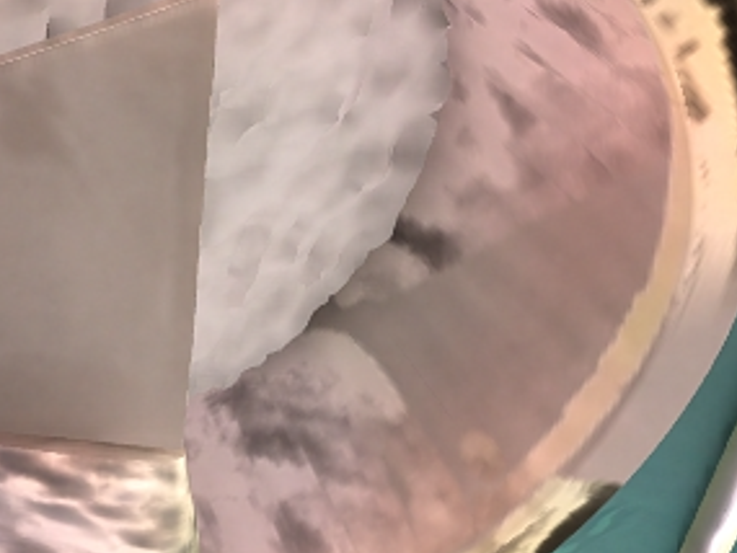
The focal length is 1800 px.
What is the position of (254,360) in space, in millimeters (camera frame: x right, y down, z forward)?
(-13, 10, 212)

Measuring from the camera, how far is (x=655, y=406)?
18.4cm

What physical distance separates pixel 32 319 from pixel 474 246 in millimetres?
89

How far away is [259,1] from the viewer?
0.562ft

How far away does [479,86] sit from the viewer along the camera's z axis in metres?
0.184

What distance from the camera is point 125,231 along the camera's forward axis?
0.105m

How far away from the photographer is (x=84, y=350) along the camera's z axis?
113mm

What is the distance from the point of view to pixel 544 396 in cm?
19.0

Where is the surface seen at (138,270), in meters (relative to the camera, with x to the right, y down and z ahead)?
(-0.014, 0.000, 0.107)

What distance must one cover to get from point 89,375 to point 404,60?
3.07 inches

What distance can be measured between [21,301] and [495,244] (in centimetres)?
8.8

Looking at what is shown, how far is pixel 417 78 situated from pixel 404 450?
4.3 centimetres

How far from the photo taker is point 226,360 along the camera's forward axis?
0.209 metres

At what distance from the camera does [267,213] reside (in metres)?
0.193

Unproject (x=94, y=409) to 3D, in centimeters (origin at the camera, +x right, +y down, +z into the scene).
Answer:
(-1.8, 0.9, 11.8)

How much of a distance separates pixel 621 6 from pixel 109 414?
5.7cm

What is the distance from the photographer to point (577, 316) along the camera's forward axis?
0.184 metres
